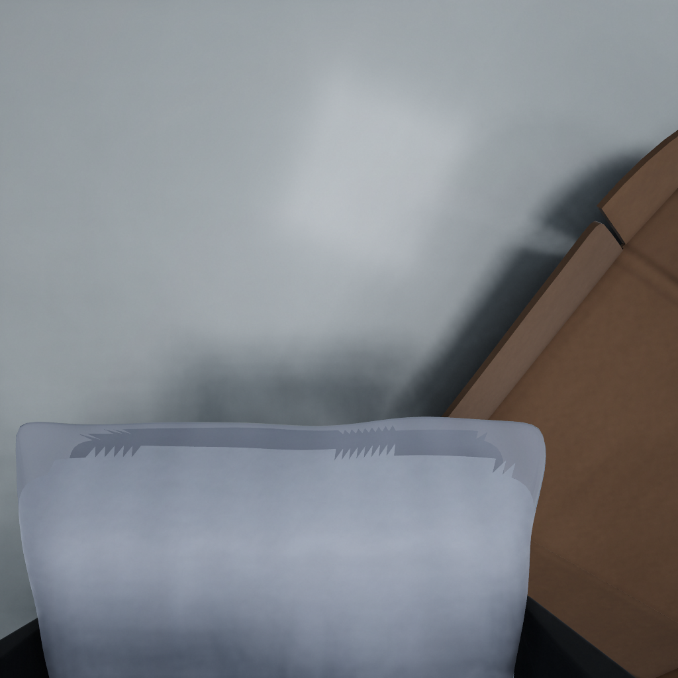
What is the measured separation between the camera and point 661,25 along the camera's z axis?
0.440ft

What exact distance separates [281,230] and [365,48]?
0.204ft

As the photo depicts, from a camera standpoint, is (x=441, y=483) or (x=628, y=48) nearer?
(x=441, y=483)

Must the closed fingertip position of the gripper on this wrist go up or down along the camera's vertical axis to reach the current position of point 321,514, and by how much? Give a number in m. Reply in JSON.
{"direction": "up", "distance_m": 0.030}

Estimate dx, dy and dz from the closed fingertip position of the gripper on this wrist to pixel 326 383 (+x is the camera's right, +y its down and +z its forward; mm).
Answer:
(5, -37, 81)

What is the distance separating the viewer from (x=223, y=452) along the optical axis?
6.5 centimetres

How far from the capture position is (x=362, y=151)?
14.3 cm

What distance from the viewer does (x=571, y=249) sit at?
109 millimetres

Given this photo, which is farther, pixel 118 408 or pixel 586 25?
pixel 118 408

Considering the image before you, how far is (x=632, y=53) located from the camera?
0.136m

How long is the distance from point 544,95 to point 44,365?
0.647ft

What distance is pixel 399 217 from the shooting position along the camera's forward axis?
14.8 centimetres

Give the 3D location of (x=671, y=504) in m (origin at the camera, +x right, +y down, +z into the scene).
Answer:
(0.120, 0.060, 0.156)

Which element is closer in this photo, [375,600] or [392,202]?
[375,600]

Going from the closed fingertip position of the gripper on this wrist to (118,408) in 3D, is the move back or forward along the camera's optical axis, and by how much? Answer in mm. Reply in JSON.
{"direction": "forward", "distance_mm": 83}

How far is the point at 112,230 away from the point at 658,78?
186mm

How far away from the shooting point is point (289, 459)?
0.209 feet

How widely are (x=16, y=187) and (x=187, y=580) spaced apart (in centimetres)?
14.9

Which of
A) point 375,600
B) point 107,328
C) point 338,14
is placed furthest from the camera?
point 107,328

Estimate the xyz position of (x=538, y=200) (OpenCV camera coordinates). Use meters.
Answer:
(0.068, -0.047, 0.146)

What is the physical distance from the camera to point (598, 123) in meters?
0.141

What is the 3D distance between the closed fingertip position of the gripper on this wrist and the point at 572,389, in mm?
115

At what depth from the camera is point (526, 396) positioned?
146 millimetres

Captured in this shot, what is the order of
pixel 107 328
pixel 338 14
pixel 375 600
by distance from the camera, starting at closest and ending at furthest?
pixel 375 600
pixel 338 14
pixel 107 328

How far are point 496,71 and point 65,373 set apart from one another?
7.17 inches

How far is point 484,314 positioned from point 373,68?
0.090m

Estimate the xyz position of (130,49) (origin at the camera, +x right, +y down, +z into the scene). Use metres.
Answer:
(-0.065, -0.091, 0.135)
